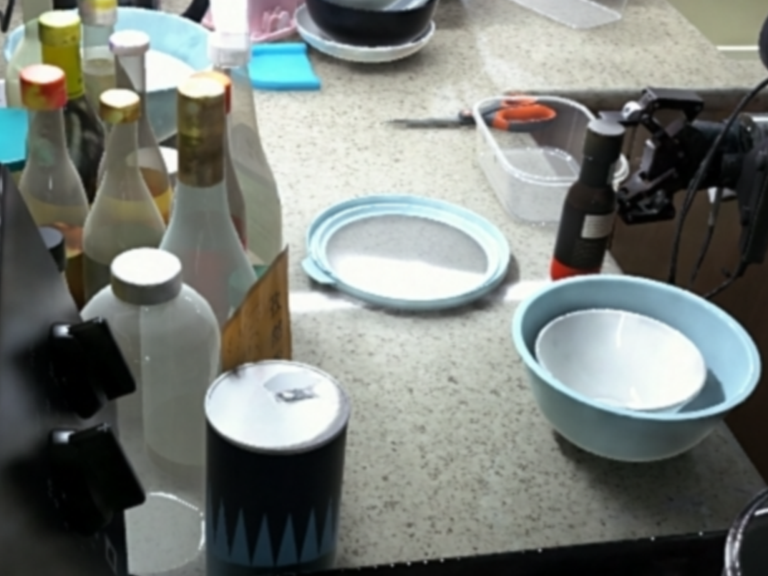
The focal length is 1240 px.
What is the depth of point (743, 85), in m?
1.565
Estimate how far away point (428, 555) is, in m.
0.839
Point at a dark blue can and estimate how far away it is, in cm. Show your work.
Location: (254, 410)
Edge pixels: (205, 470), (343, 469)
Apparent size = √((343 - 205)² + (470 - 469)²) = 138 px
Real size ≈ 8.2 cm
Distance = focal length · real size / apparent size = 1240 · 8.2 / 138 = 73.7 cm
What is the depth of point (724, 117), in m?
1.601
